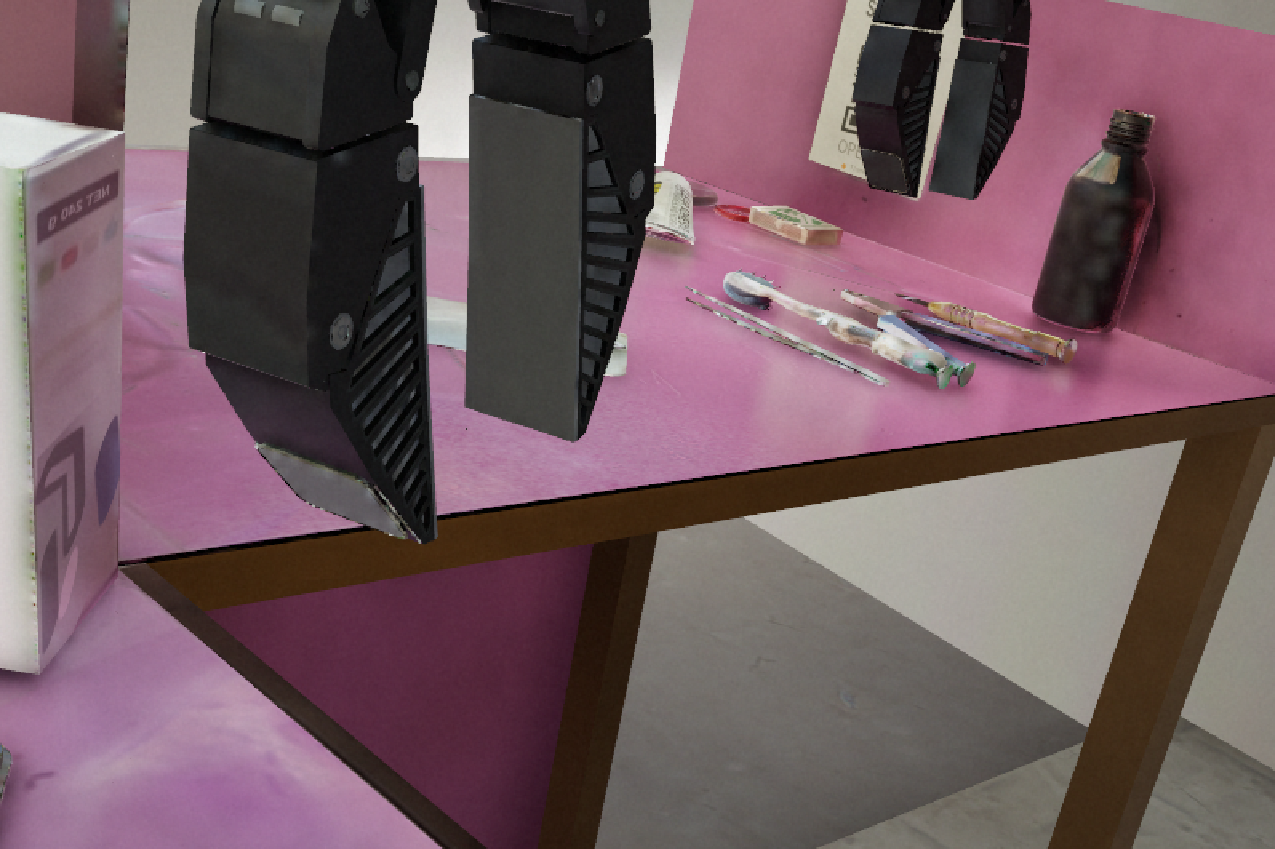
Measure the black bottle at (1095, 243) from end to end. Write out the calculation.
Real span ≈ 10.7 cm
Endpoints: (1070, 329), (1125, 143)
Span in pixels = √((1125 − 1070)² + (329 − 143)²) = 194 px
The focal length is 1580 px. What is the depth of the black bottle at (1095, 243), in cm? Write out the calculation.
Distance from the camera = focal length × real span ÷ span in pixels = 1580 × 10.7 ÷ 194 = 87.1 cm
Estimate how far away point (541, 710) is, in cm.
135.9
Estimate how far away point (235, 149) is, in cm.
23.2
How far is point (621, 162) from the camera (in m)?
0.30
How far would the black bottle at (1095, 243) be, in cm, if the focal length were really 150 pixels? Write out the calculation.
Distance from the camera = focal length × real span ÷ span in pixels = 150 × 10.7 ÷ 194 = 8.3 cm
